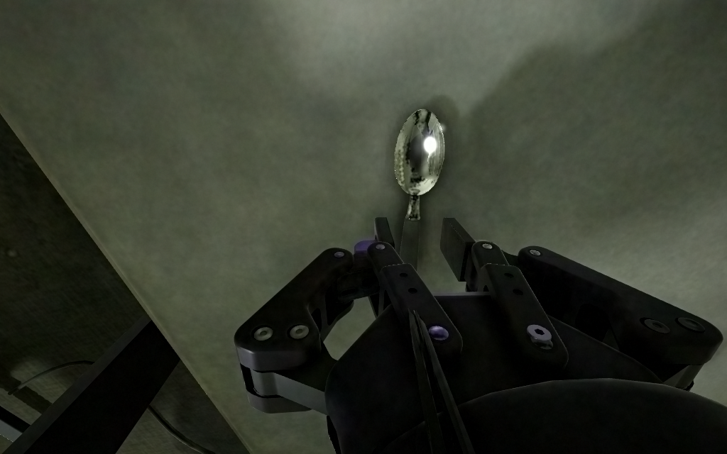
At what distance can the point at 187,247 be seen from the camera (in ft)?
0.660

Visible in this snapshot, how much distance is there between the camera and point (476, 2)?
0.478 ft

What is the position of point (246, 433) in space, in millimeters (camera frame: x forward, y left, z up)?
(292, 122, -216)

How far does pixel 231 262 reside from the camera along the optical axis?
0.680 ft

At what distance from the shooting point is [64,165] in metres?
0.176

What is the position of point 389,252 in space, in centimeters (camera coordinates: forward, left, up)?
(11.9, -1.1, -1.1)

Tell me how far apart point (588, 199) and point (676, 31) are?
0.320ft

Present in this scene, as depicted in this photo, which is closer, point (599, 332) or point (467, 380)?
point (467, 380)

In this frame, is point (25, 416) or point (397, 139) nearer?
point (397, 139)

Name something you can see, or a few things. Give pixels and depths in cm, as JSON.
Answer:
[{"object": "spoon", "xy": [412, 176], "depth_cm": 18.0}]

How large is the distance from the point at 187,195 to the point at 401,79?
0.155m

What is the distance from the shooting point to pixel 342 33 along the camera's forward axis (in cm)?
15.0

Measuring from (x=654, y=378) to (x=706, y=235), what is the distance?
229 mm

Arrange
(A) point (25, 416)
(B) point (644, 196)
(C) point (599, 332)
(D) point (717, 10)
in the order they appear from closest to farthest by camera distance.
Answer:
(C) point (599, 332) → (D) point (717, 10) → (B) point (644, 196) → (A) point (25, 416)

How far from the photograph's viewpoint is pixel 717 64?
0.159 m

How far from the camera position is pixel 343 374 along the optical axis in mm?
68

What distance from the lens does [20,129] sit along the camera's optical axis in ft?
0.548

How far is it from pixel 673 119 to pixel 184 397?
49.47 inches
